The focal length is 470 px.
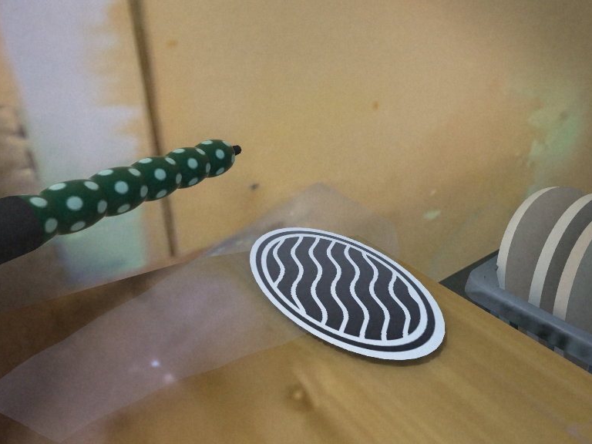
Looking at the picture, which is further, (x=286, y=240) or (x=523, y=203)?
(x=523, y=203)

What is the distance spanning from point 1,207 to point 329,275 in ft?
0.404

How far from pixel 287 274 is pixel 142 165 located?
0.254ft

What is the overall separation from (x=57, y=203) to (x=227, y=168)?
0.096 m

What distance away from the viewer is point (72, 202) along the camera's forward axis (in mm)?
168

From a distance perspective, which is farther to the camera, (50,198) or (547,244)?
(547,244)

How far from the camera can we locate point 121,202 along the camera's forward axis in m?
0.187

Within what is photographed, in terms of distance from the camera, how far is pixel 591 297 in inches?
16.69

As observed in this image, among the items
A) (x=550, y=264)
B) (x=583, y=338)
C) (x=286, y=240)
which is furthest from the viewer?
(x=550, y=264)

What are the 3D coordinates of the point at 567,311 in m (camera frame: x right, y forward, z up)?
(0.240, 0.403, -0.079)

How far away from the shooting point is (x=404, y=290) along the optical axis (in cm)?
19.4

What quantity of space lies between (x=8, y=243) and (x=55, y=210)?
1.9 cm

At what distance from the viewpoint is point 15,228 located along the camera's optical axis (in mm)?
150

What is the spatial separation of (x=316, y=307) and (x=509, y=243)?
1.157 ft

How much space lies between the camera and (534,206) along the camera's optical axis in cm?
48.5

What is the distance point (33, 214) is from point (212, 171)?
9.5 cm

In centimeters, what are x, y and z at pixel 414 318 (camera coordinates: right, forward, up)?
(4.6, 17.9, -3.7)

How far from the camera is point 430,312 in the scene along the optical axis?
18.2cm

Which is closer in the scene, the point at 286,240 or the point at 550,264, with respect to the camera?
the point at 286,240

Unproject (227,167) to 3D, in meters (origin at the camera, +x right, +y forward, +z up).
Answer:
(-0.036, 0.244, 0.028)

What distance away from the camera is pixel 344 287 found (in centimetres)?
19.8

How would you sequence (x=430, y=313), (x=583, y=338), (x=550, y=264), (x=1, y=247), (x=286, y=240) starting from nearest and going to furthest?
(x=1, y=247) < (x=430, y=313) < (x=286, y=240) < (x=583, y=338) < (x=550, y=264)

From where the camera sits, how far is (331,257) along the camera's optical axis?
0.218m
